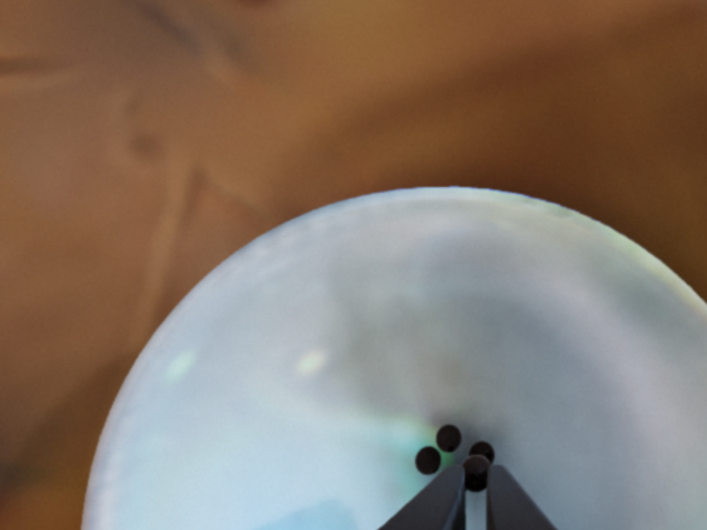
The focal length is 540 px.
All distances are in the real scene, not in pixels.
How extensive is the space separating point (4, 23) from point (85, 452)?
0.377ft

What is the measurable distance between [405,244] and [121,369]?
87 millimetres

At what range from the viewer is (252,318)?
4.44 inches

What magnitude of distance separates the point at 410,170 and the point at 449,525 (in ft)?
0.276

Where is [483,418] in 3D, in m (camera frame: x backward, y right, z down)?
(-0.121, 0.030, 0.033)

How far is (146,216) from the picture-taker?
15.6 cm

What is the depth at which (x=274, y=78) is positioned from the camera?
14.4 cm

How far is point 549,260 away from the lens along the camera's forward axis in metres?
0.099

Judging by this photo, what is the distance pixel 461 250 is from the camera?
0.109m

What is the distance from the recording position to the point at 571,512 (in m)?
0.114

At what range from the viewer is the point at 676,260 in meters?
0.113

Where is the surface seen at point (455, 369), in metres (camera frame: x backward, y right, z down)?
(-0.122, 0.024, 0.022)

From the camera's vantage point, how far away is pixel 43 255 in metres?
0.165

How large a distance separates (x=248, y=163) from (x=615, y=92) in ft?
0.309

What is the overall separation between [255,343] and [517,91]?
0.268 ft

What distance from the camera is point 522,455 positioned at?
11.8 cm

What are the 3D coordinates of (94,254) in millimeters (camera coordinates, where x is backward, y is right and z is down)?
(-160, -61, -5)
